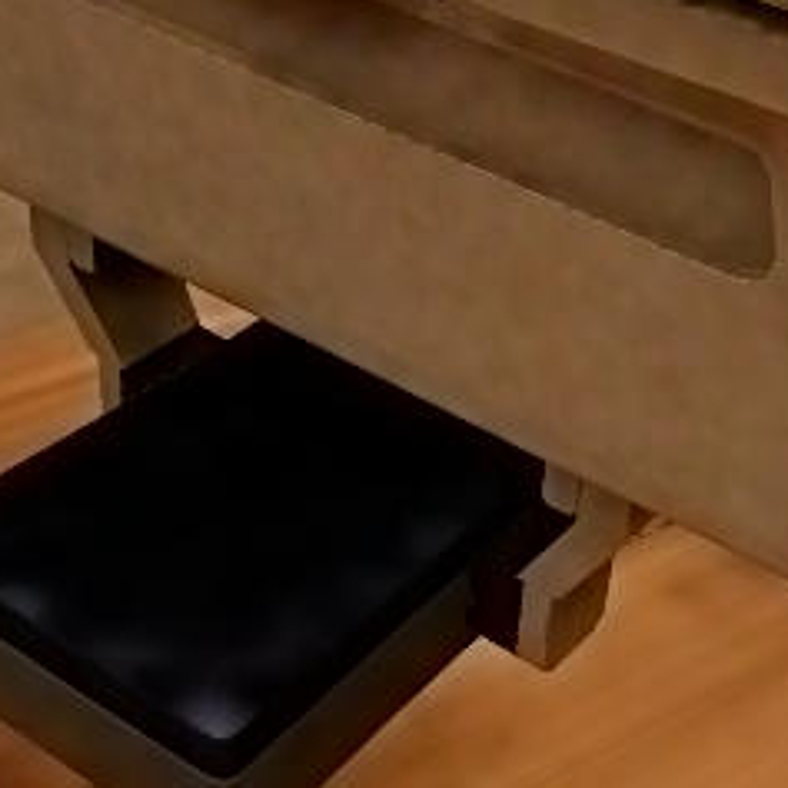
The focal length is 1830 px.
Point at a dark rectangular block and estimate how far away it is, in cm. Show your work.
Location: (314, 550)
Edges: (60, 442), (418, 693)
Apparent span = √((418 − 60)² + (693 − 442)²) = 437 px
True span ≈ 6.5 cm
Depth = focal length × true span / apparent span = 1830 × 6.5 / 437 = 27.2 cm
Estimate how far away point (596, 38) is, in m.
0.18
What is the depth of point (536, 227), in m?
0.22
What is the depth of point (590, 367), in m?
0.22
